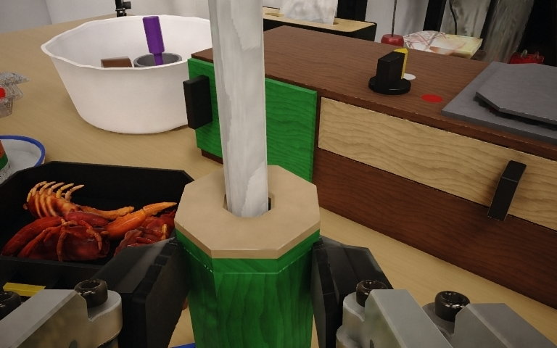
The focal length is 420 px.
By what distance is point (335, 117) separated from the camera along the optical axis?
0.325 m

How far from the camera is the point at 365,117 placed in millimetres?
309

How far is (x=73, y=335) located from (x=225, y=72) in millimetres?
56

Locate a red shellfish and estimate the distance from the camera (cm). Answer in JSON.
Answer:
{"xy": [90, 238], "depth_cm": 29.2}

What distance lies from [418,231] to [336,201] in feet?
0.243

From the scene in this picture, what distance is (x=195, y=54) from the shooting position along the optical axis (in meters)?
0.394

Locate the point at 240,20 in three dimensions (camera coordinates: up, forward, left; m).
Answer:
(0.030, 0.083, 0.008)

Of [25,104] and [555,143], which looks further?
[25,104]

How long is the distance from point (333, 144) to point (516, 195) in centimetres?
13.5

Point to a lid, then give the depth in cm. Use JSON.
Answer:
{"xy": [525, 94], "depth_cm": 28.4}

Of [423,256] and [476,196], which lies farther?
[423,256]

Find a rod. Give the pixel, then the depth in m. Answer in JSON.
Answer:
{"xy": [241, 43], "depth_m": 0.085}

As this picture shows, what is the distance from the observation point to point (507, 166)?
253mm

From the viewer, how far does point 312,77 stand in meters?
0.341

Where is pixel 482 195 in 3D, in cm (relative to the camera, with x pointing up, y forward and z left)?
(-1.4, 27.9, -13.7)

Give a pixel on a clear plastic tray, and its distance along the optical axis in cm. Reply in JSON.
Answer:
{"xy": [15, 78], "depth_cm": 52.3}

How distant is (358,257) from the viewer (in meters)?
0.098

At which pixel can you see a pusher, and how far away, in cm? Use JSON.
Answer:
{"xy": [157, 40], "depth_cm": 48.4}

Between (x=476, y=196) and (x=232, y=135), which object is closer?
(x=232, y=135)

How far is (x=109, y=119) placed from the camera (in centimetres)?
48.4

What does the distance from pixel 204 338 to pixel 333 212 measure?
25.6 centimetres

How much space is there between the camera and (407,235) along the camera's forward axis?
33.2 centimetres
